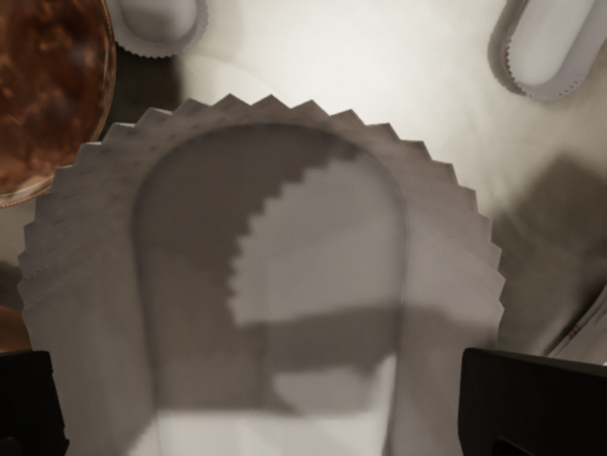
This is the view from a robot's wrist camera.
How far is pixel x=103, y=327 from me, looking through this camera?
3.5 inches.

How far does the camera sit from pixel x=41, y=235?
2.7 inches.

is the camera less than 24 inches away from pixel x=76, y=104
Yes.

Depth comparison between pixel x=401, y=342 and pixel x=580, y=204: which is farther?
Pixel x=580, y=204.

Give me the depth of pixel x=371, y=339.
4.1 inches.

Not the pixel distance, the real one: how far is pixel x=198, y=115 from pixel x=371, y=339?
2.2 inches.

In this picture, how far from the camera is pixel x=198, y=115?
2.8 inches.

